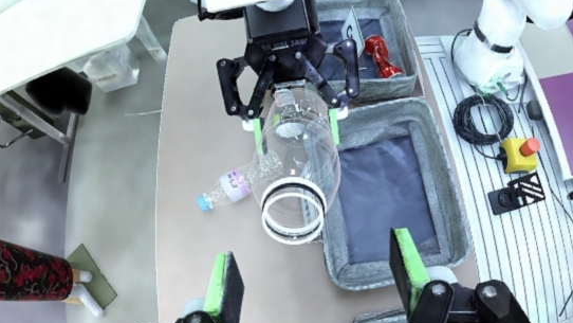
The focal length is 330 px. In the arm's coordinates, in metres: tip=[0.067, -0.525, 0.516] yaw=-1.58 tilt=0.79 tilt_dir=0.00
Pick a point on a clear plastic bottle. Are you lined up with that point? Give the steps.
Clear plastic bottle: pixel (289, 135)
Going straight down, the gripper lands at: (326, 276)
Offset right in the picture ≈ -0.010 m
Offset up in the picture ≈ 0.092 m
Picture right, in the arm's axes = (cos(yaw), sin(yaw)) = (cos(-1.58), sin(-1.58)) = (-0.009, -1.000)
Picture up, in the arm's axes = (-sin(yaw), cos(yaw)) = (1.000, -0.009)
Move = offset right · picture right + offset up · picture up = -0.010 · (-0.009, -1.000) + 0.092 · (1.000, -0.009) = (0.092, 0.009) m
Target = tip + move = (0.067, -0.525) + (0.092, 0.009) = (0.159, -0.516) m
Distance to move = √(0.092² + 0.009²) = 0.092 m
Lined up (within 0.02 m)? 0.092 ≥ 0.02, so no
